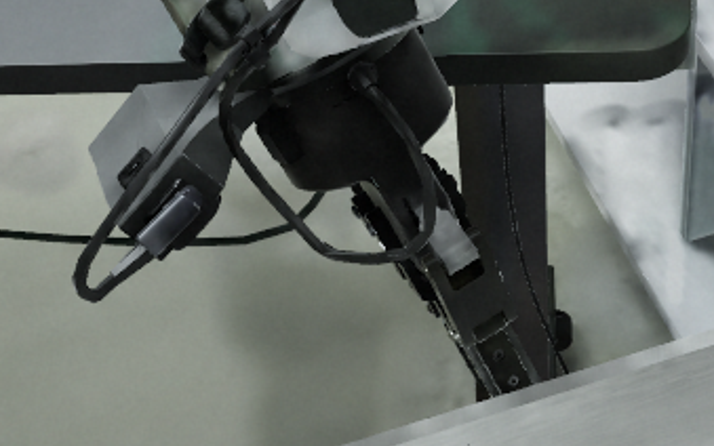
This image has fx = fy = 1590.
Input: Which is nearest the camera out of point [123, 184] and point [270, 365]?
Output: point [123, 184]
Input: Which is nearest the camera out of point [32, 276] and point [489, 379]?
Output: point [489, 379]
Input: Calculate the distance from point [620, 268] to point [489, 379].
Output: ~3.9 ft
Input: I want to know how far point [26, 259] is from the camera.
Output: ~6.3 ft
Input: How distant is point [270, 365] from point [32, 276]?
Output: ~1.1 ft
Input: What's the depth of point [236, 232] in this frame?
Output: ~6.3 ft
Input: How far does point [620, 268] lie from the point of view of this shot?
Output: ~6.0 ft
